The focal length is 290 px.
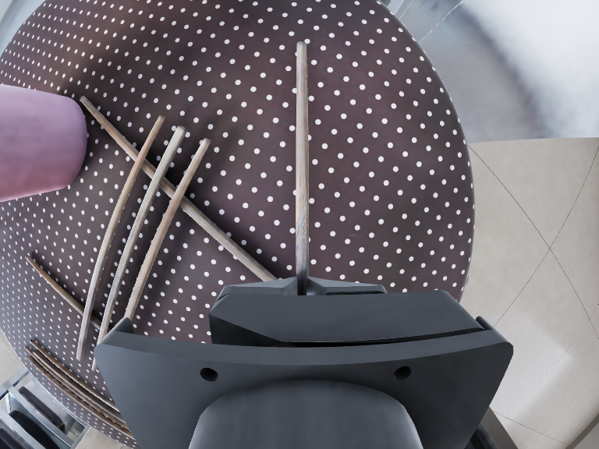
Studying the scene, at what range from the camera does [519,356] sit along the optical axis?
1.070 m

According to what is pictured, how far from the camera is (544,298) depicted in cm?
100.2

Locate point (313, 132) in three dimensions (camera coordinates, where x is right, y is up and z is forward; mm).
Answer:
(9, 61, 182)

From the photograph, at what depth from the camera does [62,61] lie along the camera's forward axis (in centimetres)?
16.4

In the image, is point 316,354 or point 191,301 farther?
point 191,301

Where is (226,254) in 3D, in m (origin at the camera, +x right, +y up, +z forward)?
(-0.052, -0.021, 0.200)

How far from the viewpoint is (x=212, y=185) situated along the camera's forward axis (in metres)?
0.190

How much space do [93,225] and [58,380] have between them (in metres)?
0.245

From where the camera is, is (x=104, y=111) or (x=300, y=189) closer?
(x=300, y=189)

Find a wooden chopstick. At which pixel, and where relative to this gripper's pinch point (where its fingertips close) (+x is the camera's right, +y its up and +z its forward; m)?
[300,65], offset (-0.001, 0.112, -0.033)

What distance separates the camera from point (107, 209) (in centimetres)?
19.3

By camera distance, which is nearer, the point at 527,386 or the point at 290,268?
the point at 290,268

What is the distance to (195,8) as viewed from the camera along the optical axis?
161 mm

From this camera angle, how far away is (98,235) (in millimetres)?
198

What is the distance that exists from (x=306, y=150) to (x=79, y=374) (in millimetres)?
344

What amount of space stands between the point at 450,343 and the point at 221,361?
49 millimetres

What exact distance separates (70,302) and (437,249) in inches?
12.79

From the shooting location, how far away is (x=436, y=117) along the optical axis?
6.96 inches
